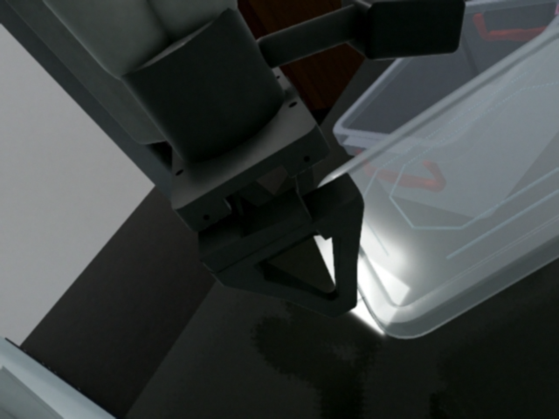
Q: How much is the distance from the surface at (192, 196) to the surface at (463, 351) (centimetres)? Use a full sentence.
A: The 3D distance between the surface at (192, 196) and the surface at (463, 351) comes to 22.6 cm.
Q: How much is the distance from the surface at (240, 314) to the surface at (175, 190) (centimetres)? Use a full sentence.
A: The 3D distance between the surface at (240, 314) and the surface at (175, 190) comes to 29.3 cm.
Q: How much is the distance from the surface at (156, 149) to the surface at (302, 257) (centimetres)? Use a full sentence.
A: The 3D distance between the surface at (156, 149) and the surface at (302, 257) comes to 46.1 cm.
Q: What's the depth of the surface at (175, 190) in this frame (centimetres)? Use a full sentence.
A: As far as I can tell, the surface at (175, 190) is 19.9 cm from the camera.
